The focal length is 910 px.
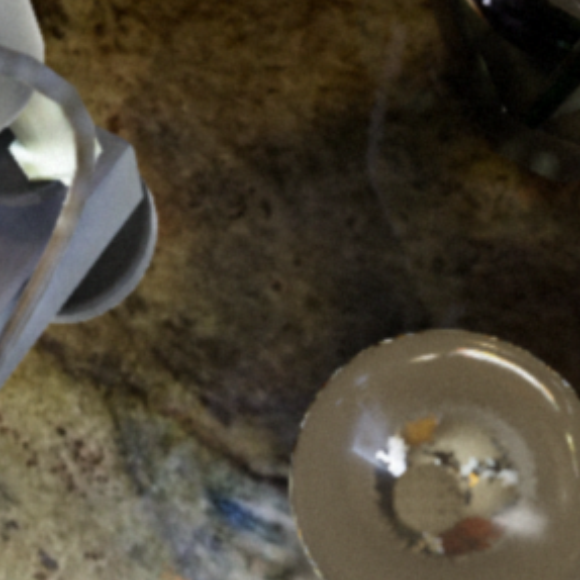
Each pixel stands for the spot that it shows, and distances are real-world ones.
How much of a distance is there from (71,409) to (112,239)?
0.25 m

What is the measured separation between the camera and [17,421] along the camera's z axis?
16.52 inches

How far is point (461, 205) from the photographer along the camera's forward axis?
450 mm

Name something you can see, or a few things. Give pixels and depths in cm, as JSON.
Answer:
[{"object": "small bowl", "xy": [425, 532], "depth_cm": 40.0}]

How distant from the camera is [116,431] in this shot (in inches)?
16.44

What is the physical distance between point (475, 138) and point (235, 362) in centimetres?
16.3

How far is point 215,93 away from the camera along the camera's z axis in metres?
0.47

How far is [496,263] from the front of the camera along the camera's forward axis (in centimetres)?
44.0

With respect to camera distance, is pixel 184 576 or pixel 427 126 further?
pixel 427 126

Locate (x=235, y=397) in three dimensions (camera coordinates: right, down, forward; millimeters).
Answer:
(-26, 50, 422)

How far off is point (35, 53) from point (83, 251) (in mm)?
48

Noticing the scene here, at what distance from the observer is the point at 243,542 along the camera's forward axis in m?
0.40

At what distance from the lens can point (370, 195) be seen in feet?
1.48

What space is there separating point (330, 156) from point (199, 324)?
0.351 feet

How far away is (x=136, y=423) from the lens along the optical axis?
41.9 centimetres

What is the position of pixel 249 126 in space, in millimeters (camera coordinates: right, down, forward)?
(-21, -82, 465)
